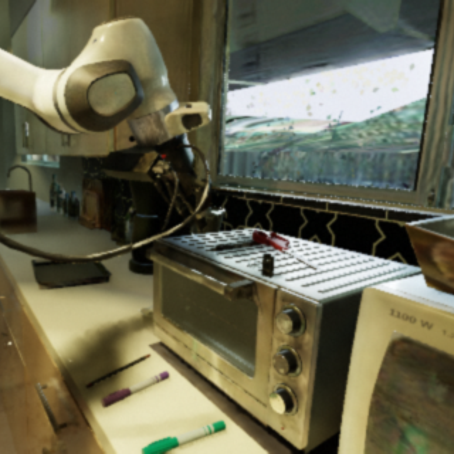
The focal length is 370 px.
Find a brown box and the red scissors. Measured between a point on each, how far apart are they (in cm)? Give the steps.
Brown box: pixel (23, 206), depth ≈ 201.6 cm
Red scissors: pixel (261, 237), depth ≈ 75.0 cm
Difference in the image plane ≈ 103.2 cm
Depth difference = 201.6 - 75.0 = 126.6 cm
Straight-line distance = sqrt(difference in the image plane^2 + depth difference^2) = sqrt(103.2^2 + 126.6^2) = 163.3 cm
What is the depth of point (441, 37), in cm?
77.1
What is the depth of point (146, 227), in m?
1.365
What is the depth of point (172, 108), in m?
0.559
